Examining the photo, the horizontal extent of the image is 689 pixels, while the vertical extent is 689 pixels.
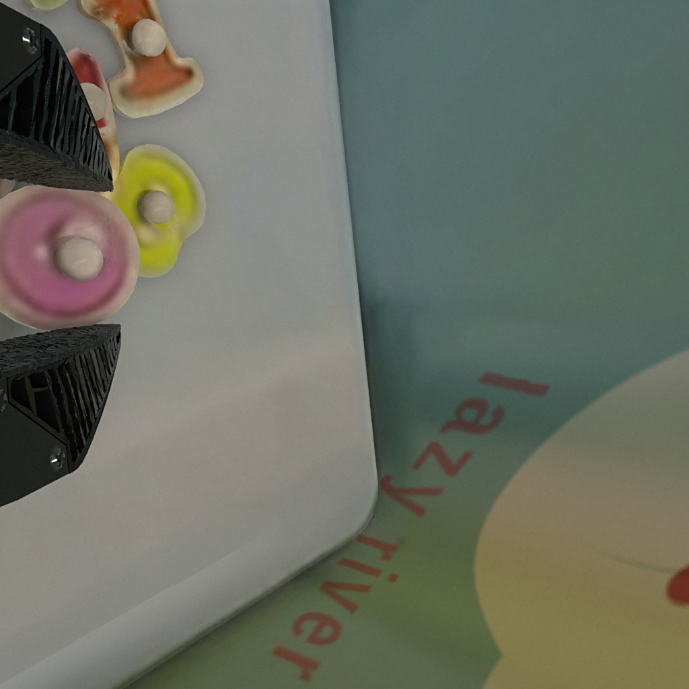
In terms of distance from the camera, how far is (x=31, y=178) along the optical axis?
17.1 cm

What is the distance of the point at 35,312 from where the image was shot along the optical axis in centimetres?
18.5

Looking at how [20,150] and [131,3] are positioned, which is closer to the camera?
[20,150]

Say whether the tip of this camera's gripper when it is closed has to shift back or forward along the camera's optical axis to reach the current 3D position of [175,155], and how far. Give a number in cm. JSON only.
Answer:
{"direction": "forward", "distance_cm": 5.8}

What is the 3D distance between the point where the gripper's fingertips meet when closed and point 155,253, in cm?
5.6

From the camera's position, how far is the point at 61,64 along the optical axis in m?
0.152

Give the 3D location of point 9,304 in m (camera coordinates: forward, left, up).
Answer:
(0.180, 0.085, 0.010)

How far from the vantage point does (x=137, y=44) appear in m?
0.233

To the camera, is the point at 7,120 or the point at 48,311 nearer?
the point at 7,120

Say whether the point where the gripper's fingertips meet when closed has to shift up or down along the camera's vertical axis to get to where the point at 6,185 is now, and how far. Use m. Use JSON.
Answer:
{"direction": "up", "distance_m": 0.024}

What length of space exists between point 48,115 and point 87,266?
0.045m

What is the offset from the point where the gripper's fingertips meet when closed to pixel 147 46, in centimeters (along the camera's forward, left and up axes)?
(3.5, -0.2, 7.4)

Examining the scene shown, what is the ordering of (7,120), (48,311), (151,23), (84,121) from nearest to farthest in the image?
(7,120), (84,121), (48,311), (151,23)

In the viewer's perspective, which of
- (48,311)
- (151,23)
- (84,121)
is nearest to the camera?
(84,121)

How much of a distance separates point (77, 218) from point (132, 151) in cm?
6.2

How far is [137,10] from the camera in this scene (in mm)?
240

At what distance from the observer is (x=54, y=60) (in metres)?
0.151

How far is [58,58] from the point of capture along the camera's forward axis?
5.95 inches

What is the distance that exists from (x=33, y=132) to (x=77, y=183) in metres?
0.039

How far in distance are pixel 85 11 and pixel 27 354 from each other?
13.5 cm

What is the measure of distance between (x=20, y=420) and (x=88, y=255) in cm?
6.1

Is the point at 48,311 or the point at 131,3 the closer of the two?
the point at 48,311

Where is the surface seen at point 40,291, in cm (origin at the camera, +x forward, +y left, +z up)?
(18.5, 8.0, 1.4)

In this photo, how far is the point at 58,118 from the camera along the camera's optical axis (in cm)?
15.1

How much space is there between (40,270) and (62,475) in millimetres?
61

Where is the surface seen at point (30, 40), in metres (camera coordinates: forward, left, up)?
(0.138, 0.061, 0.059)

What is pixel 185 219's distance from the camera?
26.2 centimetres
